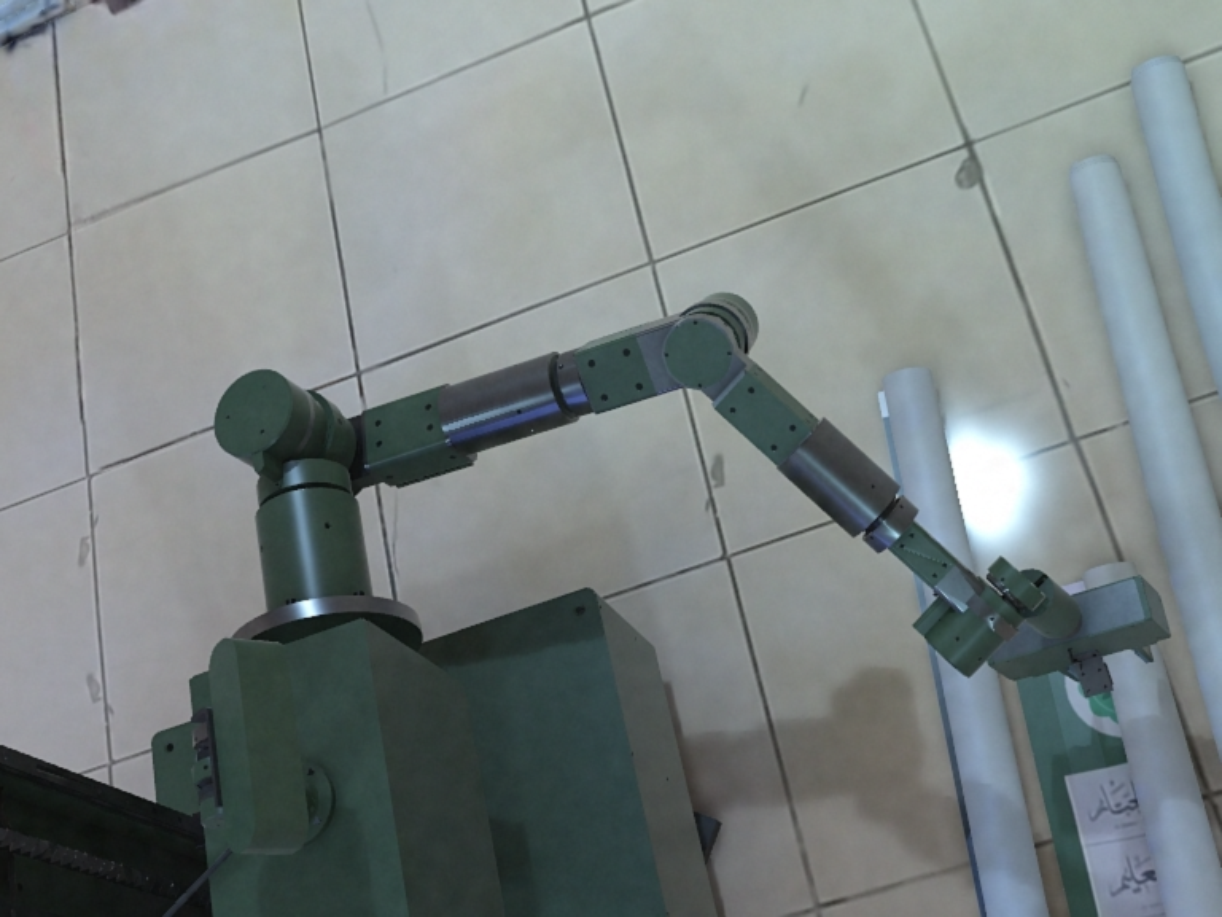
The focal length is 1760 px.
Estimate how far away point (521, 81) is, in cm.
235.8
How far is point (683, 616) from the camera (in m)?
1.982
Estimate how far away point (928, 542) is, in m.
1.474
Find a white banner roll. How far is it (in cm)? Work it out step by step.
Location: (1132, 344)
Endpoints: (1139, 463), (1200, 447)
Span in pixels = sqrt((1200 - 1139)^2 + (463 - 447)^2) = 63 px
Physical span: about 6.3 cm
Depth = focal length * physical span / span in pixels = 1760 * 6.3 / 63 = 176.0 cm
